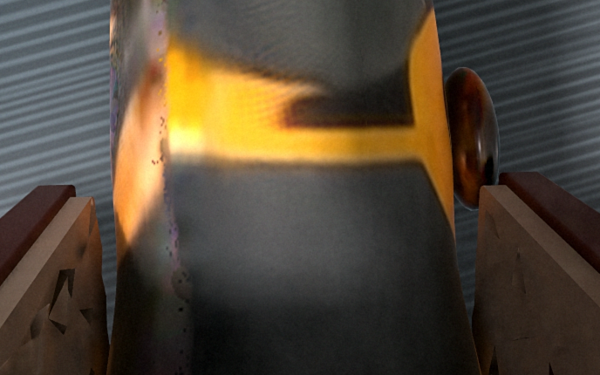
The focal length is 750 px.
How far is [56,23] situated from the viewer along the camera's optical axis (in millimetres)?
135

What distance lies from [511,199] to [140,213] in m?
0.03

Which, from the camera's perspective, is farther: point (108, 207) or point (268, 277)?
point (108, 207)

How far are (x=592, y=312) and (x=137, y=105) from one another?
0.04m

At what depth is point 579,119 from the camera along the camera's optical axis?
0.14 metres

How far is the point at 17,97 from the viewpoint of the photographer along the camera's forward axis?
0.433 ft

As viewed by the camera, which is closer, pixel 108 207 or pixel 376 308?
pixel 376 308

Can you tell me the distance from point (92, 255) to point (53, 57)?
0.263 feet

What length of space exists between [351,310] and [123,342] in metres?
0.02

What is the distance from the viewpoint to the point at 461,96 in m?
0.07

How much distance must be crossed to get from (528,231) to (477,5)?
0.09 meters

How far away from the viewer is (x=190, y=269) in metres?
0.06

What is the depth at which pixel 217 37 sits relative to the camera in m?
0.06

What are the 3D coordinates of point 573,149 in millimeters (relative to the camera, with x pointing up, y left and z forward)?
(7, -48, 135)

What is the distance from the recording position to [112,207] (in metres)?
0.13

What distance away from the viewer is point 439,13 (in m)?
0.14

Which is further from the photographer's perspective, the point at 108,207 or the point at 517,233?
the point at 108,207

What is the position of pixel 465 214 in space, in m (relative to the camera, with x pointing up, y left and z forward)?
(-0.005, -0.028, 0.132)

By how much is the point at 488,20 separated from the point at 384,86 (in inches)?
3.32

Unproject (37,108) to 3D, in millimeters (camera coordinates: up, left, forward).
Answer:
(14, 47, 132)

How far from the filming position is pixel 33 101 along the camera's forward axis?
132mm
